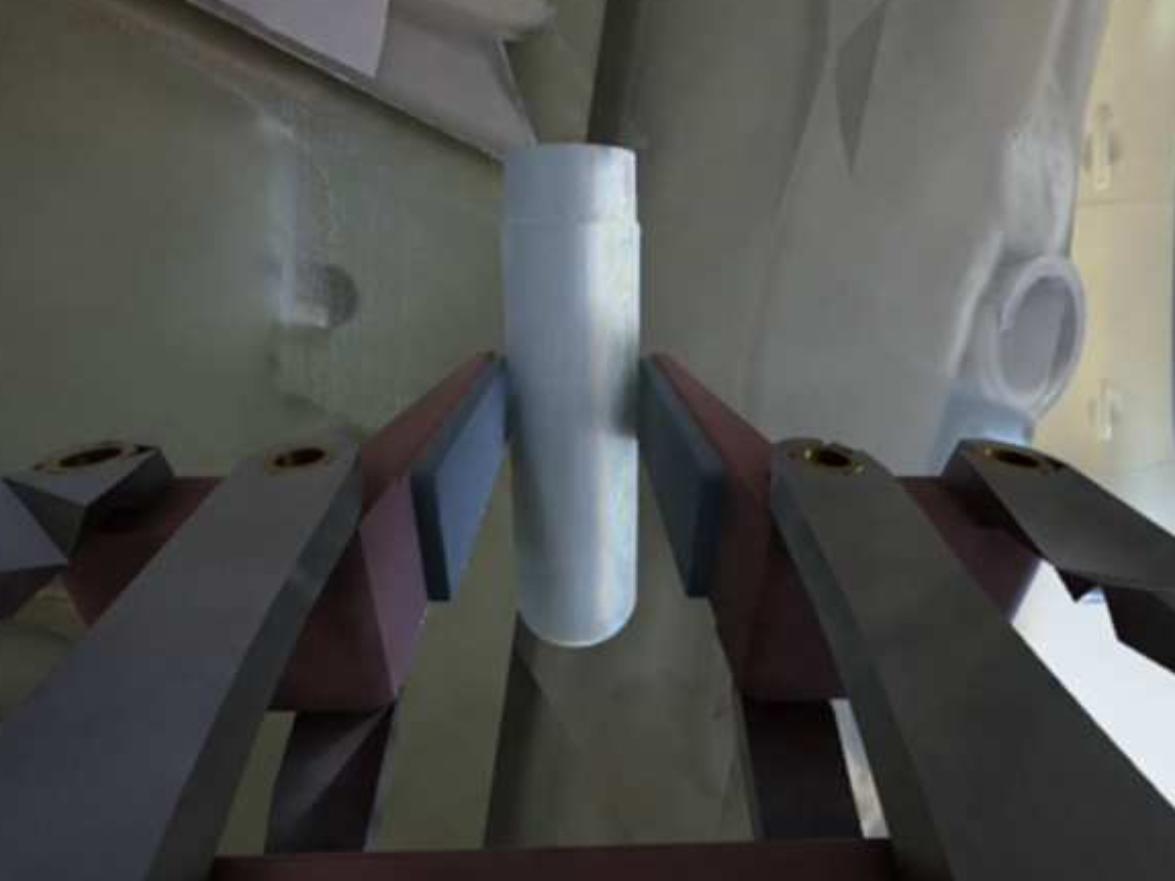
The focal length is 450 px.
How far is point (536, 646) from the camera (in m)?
0.297
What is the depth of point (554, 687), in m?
0.270
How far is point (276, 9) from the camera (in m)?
0.140
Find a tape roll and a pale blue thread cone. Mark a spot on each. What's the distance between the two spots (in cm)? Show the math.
Tape roll: pixel (1055, 264), depth ≈ 13.7 cm
Pale blue thread cone: pixel (558, 475), depth ≈ 10.3 cm
Offset across the image ≈ 16.1 cm
Depth offset = 13.7 − 10.3 = 3.4 cm
Total distance = √(offset across the image² + depth offset²) = √(16.1² + 3.4²) = 16.5 cm
